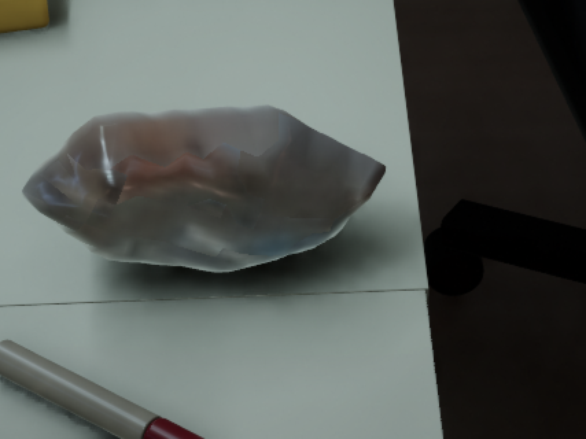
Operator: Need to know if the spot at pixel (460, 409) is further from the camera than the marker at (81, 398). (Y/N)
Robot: Y
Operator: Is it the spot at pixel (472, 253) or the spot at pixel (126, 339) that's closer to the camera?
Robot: spot at pixel (126, 339)
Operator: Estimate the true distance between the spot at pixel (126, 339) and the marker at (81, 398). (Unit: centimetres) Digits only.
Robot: 6
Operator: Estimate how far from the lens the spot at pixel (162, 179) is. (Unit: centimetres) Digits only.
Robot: 94
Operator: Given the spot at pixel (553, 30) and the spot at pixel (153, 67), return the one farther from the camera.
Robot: spot at pixel (553, 30)
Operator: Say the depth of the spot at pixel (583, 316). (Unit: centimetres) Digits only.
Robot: 212
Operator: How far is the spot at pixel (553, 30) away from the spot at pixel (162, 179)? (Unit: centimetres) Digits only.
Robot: 76
